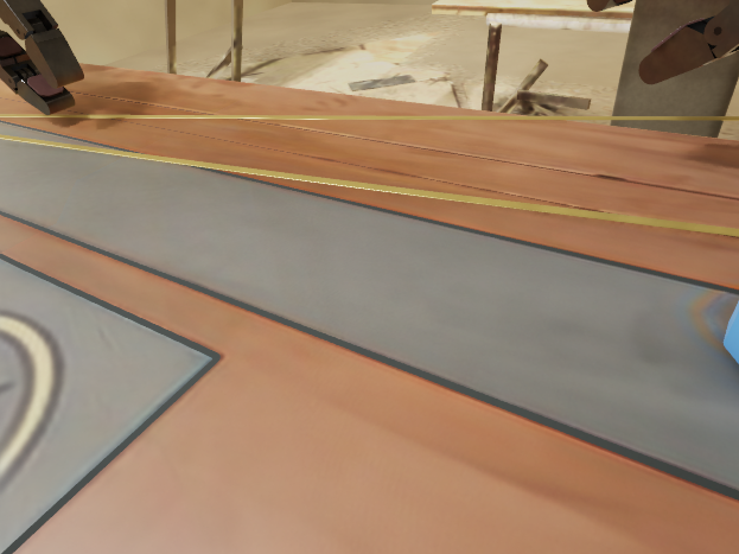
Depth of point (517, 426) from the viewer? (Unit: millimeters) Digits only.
228
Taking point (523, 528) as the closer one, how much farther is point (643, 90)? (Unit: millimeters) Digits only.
415
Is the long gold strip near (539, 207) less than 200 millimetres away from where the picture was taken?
no
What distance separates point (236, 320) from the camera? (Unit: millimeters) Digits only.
304
